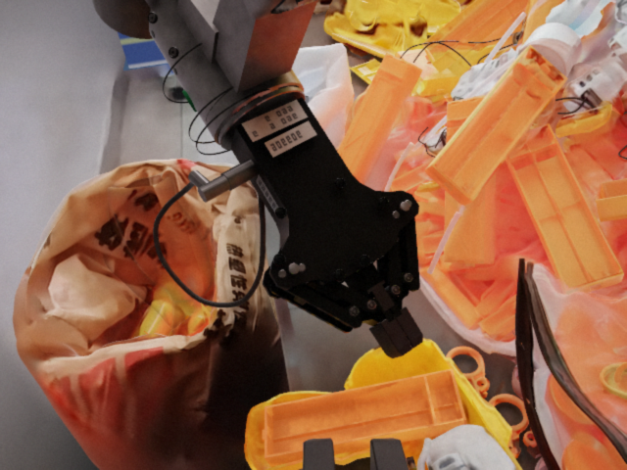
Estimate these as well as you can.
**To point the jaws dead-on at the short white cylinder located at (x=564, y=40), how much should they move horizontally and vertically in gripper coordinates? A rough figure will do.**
You'd move 16cm right and 11cm up.

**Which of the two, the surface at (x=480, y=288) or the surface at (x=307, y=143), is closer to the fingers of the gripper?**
The surface at (x=307, y=143) sits closer.

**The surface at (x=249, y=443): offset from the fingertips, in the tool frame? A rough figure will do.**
It's 4cm left, 11cm down and 14cm forward in the gripper's frame.

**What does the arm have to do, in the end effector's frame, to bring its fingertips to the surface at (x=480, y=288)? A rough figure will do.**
Shift 11cm right, 5cm down and 23cm forward.

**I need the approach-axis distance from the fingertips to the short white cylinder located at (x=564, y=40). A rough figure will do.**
That'd be 25cm.

